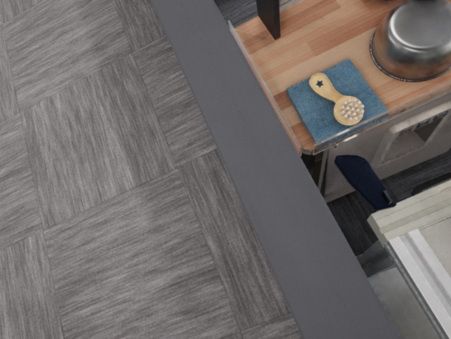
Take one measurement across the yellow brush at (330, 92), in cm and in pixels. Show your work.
Real size ≈ 9.7 cm
Endpoints: (313, 75), (359, 121)
Apparent size = √((359 - 313)² + (121 - 75)²) = 65 px
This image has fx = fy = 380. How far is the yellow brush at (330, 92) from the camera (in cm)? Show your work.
Distance = focal length · real size / apparent size = 380 · 9.7 / 65 = 56.7 cm
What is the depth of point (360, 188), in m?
0.511
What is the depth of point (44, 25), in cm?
160.3
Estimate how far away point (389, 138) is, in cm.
66.3
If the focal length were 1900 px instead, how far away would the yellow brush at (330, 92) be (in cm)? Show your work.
Distance = focal length · real size / apparent size = 1900 · 9.7 / 65 = 283.5 cm
